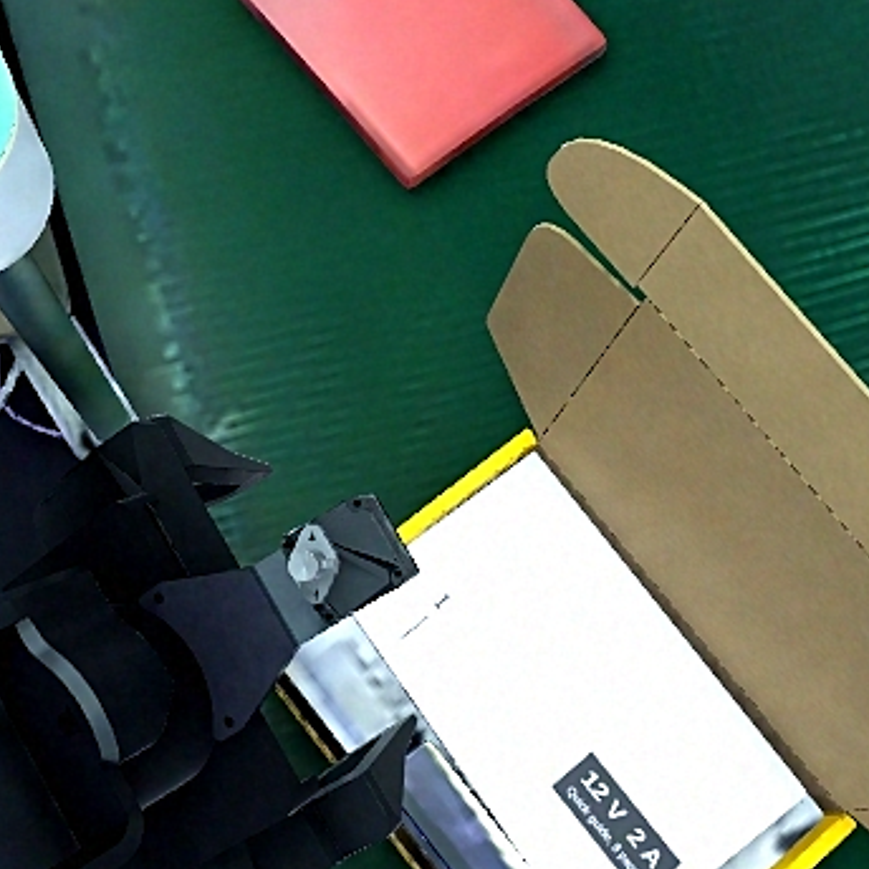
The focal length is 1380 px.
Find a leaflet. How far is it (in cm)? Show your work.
Location: (630, 814)
Endpoints: (468, 782), (670, 621)
Size in pixels = sqrt((670 - 468)^2 + (782 - 621)^2) = 258 px
True size ≈ 10.3 cm
Distance from the camera = focal length * true size / size in pixels = 1380 * 10.3 / 258 = 55.1 cm
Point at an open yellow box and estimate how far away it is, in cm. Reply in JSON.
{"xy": [862, 544], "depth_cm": 41.1}
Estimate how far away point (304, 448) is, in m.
0.603
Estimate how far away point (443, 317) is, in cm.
62.5
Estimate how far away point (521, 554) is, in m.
0.555
